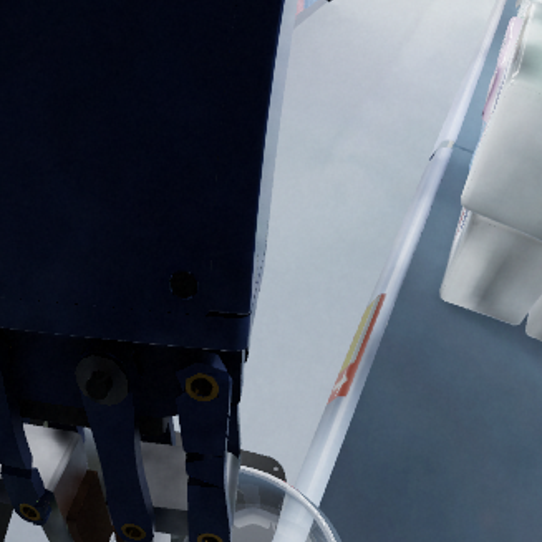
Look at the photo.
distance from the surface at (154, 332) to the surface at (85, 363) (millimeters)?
17 millimeters
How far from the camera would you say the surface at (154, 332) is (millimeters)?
72 millimeters
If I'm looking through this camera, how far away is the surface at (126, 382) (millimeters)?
79 millimeters
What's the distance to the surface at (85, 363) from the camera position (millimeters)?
78 millimeters
